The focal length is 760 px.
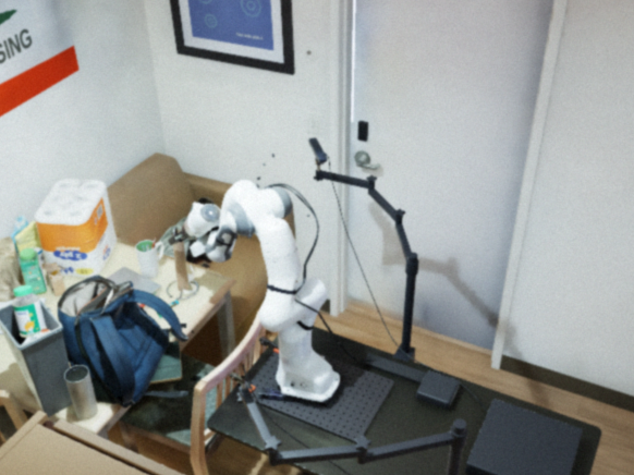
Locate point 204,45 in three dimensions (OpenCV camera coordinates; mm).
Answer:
(-529, -902, 3563)

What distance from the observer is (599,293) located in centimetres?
332.4

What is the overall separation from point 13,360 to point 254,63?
1639 mm

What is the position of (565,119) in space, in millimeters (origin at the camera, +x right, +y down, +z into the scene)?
(977, -464, 2966)

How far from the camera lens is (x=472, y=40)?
3.07 m

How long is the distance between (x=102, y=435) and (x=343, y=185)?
1658 mm

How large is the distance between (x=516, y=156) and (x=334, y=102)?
83.3 centimetres

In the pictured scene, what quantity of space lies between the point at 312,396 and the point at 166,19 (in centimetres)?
199.9

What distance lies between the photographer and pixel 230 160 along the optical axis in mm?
3903

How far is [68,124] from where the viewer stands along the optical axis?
3.36 metres

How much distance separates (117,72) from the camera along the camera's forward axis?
3.56 m

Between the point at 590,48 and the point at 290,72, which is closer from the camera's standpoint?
the point at 590,48

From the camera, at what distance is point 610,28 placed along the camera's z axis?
270.9 cm

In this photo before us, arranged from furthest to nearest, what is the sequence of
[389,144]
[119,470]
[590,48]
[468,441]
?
[389,144] > [590,48] > [468,441] > [119,470]

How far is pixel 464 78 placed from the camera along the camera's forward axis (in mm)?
3173

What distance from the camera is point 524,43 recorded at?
2976 mm

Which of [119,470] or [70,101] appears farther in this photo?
[70,101]
